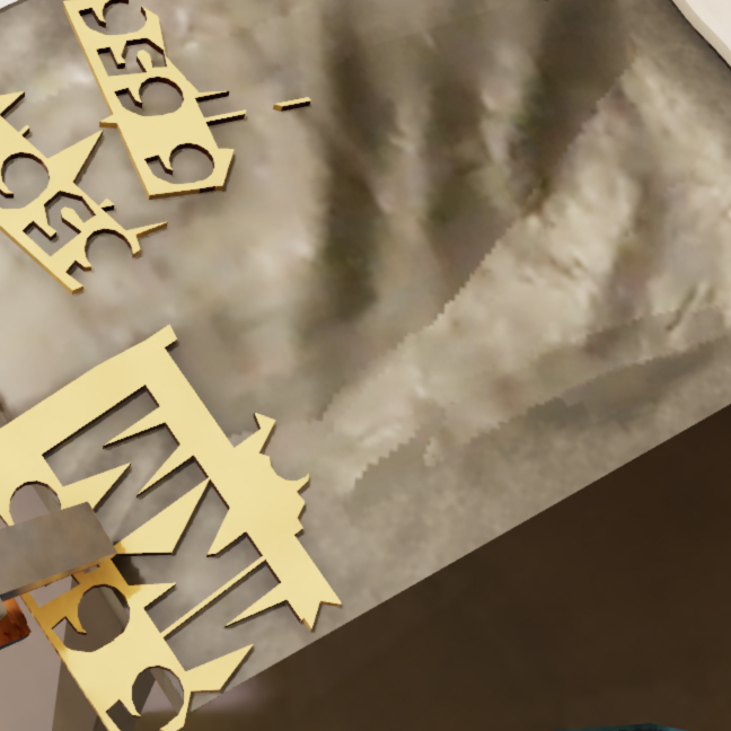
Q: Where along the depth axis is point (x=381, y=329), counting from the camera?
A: 0.444 m.
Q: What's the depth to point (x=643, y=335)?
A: 0.463 m.
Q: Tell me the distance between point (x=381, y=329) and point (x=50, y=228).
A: 0.102 m.
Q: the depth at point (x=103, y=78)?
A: 0.452 m.
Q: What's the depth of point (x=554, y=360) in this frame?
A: 0.452 m.
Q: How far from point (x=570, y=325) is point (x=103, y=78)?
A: 0.162 m.
